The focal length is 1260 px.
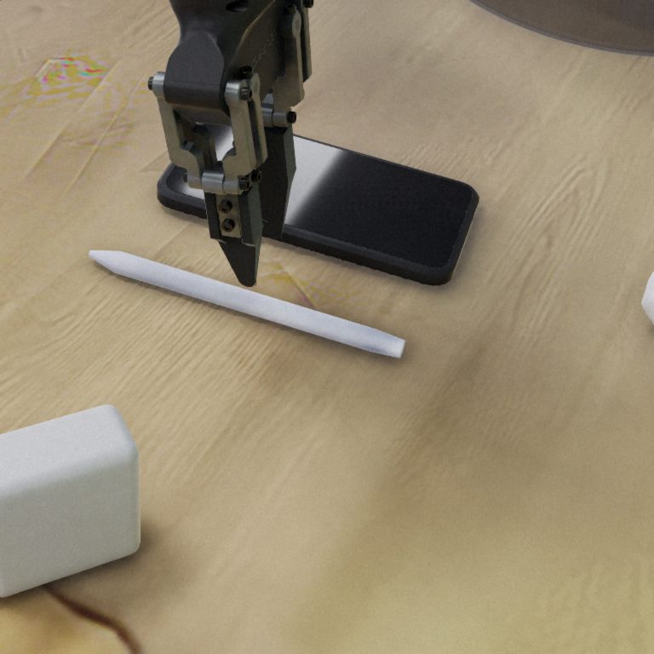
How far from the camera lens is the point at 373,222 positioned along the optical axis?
65.6cm

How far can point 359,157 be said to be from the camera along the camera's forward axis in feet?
2.28

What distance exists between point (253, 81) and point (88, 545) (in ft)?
0.63

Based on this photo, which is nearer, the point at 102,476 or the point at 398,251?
the point at 102,476

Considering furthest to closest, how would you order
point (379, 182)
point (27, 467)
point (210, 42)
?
point (379, 182) > point (210, 42) > point (27, 467)

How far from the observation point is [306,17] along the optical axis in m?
0.54

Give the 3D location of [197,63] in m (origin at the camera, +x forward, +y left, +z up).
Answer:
(0.483, 0.050, 0.101)

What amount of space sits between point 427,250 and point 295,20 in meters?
0.16

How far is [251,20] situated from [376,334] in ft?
0.57

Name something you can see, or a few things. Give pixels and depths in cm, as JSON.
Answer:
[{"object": "white pen", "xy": [279, 308], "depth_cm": 60.5}]

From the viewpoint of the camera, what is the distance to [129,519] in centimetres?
48.7

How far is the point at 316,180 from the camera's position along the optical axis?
2.214 feet

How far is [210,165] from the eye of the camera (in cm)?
53.0

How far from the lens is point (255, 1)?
1.583 feet

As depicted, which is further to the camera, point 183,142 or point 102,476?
point 183,142

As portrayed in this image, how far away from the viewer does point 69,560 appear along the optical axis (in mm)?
487

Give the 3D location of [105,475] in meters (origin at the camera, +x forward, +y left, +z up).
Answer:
(0.462, 0.081, -0.055)
